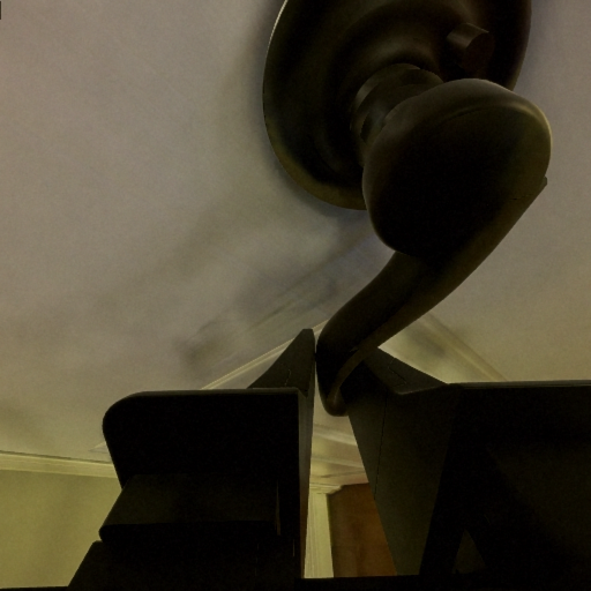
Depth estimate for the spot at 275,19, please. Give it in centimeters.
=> 6.4
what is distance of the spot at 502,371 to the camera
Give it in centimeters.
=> 21.8
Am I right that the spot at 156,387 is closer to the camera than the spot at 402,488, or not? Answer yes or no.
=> no
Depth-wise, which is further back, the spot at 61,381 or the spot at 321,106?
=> spot at 61,381
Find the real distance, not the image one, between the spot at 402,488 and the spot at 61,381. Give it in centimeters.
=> 28.6
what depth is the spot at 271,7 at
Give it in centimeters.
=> 6.3
